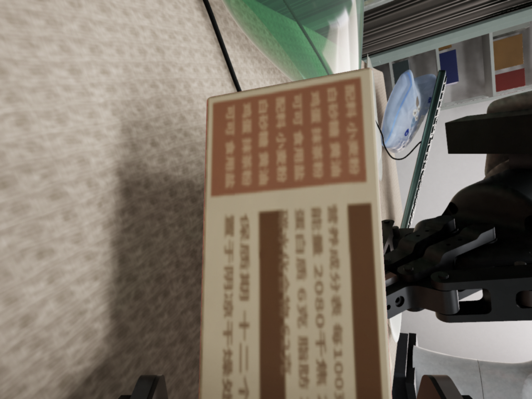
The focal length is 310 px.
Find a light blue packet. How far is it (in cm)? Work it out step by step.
Position in the image: (410, 103)
Edges: (389, 151), (419, 76)
Size in pixels = sqrt((419 - 389)^2 + (151 - 76)^2) = 81 px
True size ≈ 18.2 cm
Distance from the camera = focal length * true size / size in pixels = 310 * 18.2 / 81 = 69.7 cm
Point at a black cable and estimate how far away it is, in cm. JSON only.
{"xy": [221, 42], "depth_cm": 19.2}
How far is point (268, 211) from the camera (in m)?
0.09
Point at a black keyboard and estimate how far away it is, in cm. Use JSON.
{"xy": [415, 186], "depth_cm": 69.1}
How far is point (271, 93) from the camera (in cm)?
9.7
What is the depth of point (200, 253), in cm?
16.3
